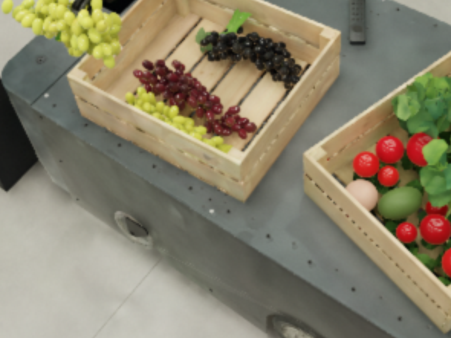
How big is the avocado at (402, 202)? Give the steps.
Actual size ~ 8.1 cm
Opposite edges: (379, 210), (421, 196)
Size in pixels = sqrt((421 - 379)**2 + (210 - 196)**2) = 44 px
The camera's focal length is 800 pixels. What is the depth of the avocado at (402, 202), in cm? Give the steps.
Depth = focal length * actual size / size in pixels = 800 * 8.1 / 44 = 147.3 cm
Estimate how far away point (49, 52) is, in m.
1.913
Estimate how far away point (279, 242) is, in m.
1.553
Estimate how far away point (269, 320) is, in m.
1.965
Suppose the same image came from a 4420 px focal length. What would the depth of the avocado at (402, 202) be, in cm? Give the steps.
Depth = focal length * actual size / size in pixels = 4420 * 8.1 / 44 = 813.7 cm
